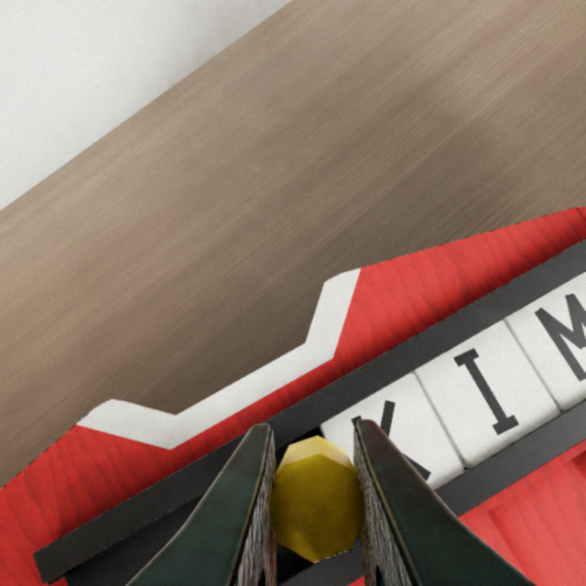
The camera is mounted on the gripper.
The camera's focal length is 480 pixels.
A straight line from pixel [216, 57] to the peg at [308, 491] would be 0.310m long.
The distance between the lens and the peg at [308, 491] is 0.080m.
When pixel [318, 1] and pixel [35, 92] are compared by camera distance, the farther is pixel [318, 1].
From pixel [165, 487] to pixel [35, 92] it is 0.229m.
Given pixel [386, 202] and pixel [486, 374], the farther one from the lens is pixel [386, 202].
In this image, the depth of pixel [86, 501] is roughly 0.136m.
